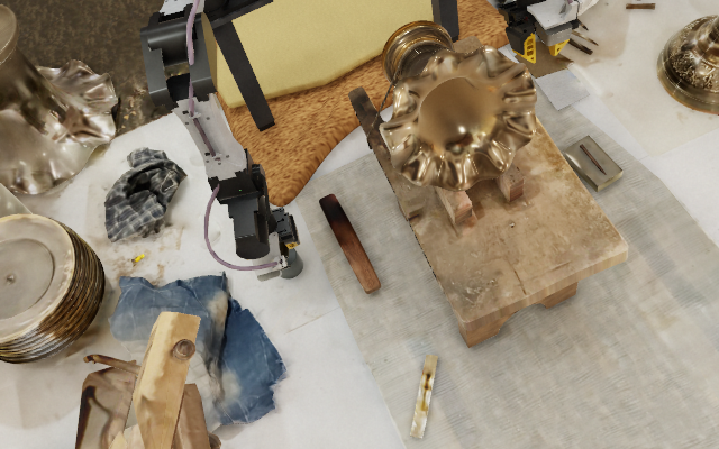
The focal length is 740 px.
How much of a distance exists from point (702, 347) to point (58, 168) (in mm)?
1420

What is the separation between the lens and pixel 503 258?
44.52 inches

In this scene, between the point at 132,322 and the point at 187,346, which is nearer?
the point at 187,346

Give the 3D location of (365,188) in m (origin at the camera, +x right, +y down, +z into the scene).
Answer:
(0.013, -0.078, 1.576)

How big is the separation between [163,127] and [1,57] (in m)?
0.379

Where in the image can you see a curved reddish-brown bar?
(355,248)

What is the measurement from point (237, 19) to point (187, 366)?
995mm

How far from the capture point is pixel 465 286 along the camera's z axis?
44.35 inches

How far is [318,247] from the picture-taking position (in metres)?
1.522

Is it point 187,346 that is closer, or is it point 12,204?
point 187,346

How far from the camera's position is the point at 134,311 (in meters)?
1.420

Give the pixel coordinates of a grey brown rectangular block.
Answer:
(611, 167)

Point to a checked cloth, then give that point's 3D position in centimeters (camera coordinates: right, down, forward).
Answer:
[139, 211], at (-48.3, -2.8, 162.3)

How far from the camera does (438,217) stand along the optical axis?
47.58 inches

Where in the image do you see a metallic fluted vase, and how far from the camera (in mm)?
[461,121], 1169 mm

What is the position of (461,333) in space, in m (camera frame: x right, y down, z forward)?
(0.187, 0.202, 1.359)

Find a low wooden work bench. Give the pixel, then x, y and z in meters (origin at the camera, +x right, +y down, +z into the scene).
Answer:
(546, 234), at (0.287, 0.015, 1.133)

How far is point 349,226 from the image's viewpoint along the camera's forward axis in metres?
1.494

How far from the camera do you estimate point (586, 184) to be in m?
1.488

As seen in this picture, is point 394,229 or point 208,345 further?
point 394,229

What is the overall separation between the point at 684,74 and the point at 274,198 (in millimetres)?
887

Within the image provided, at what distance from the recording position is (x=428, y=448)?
1.279m
